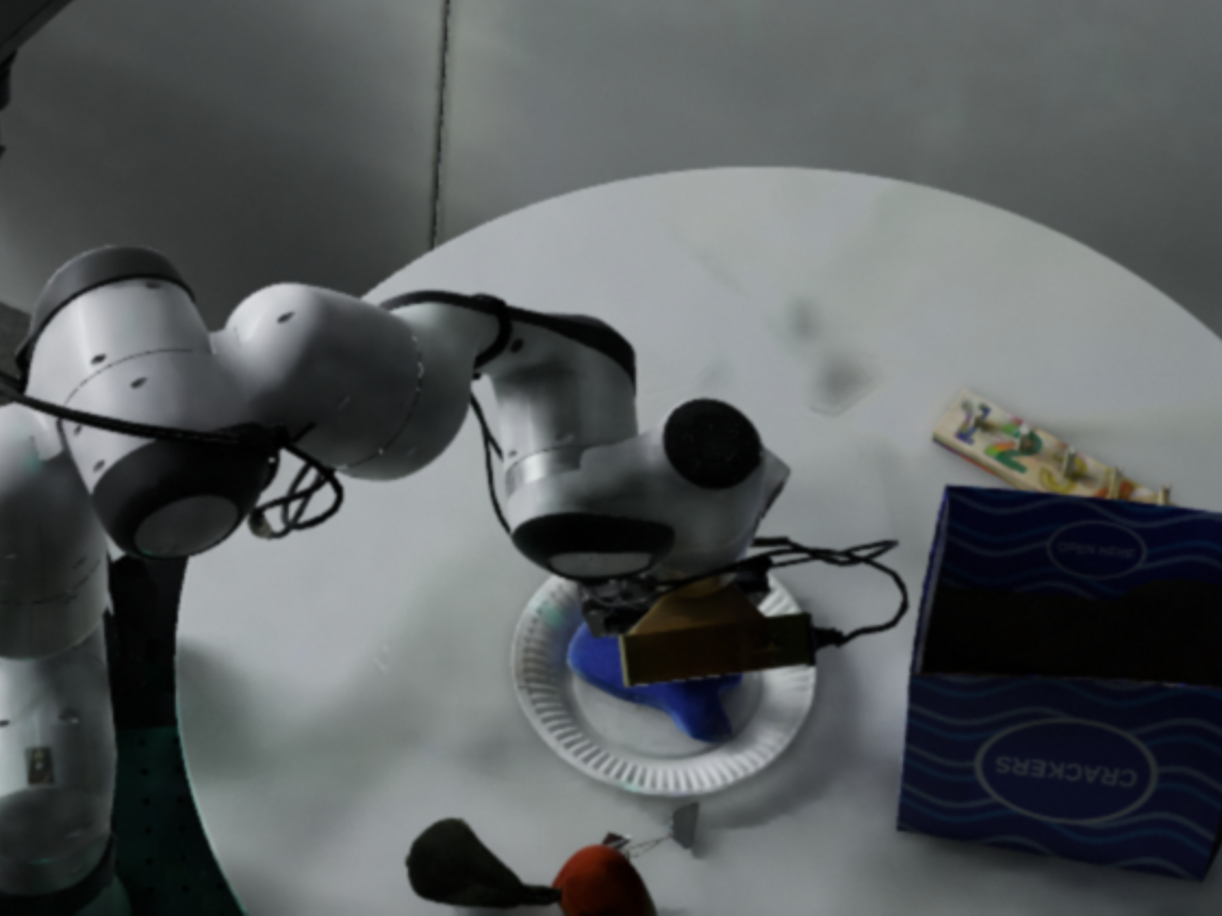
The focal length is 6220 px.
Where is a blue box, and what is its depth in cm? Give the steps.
Position in the image: (1136, 641)
Opposite edges: (1074, 861), (1128, 501)
Size in pixels = √((1128 - 1074)² + (861 - 501)²) = 364 px
True size ≈ 27.6 cm
Depth = focal length × true size / size in pixels = 6220 × 27.6 / 364 = 471.6 cm
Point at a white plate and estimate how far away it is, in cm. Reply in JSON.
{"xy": [643, 741], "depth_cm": 458.3}
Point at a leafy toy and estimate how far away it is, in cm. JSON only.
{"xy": [446, 878], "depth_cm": 442.1}
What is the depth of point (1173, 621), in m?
4.591
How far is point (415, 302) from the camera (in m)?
4.189
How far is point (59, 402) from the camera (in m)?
4.028
